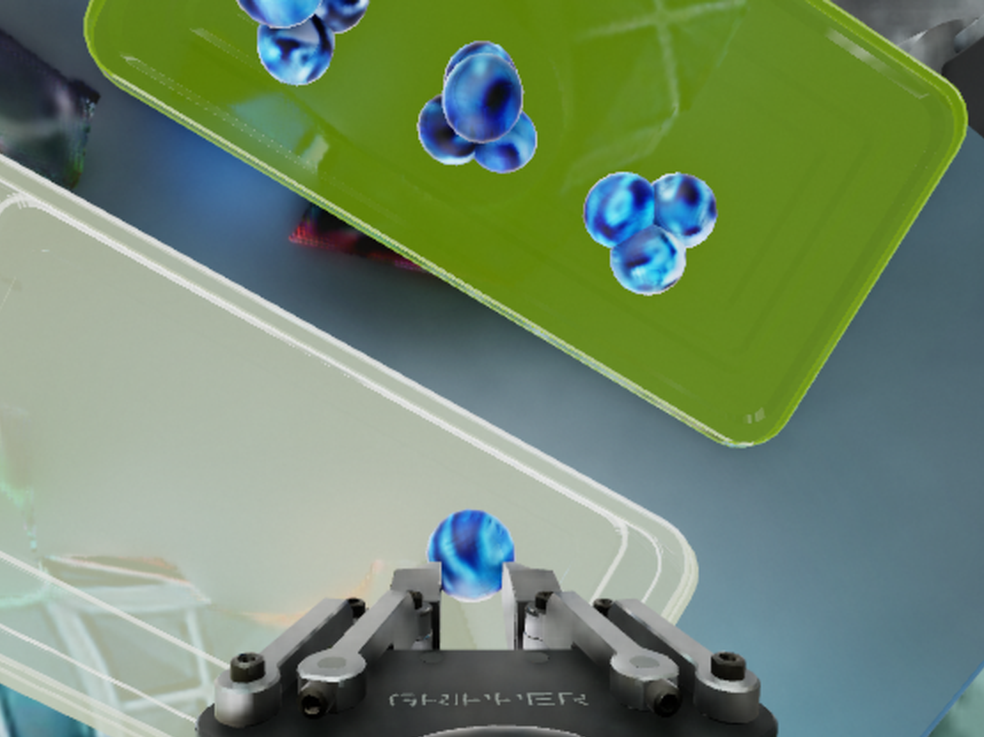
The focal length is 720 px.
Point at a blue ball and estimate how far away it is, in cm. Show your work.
Position in the image: (477, 537)
Opposite edges: (452, 514), (492, 594)
Size in the image = √((492 - 452)² + (594 - 514)²) = 89 px
Real size ≈ 2.8 cm
Depth = focal length × real size / size in the image = 720 × 2.8 / 89 = 22.7 cm
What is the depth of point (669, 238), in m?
0.268
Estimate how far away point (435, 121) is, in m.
0.259
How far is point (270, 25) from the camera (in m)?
0.243
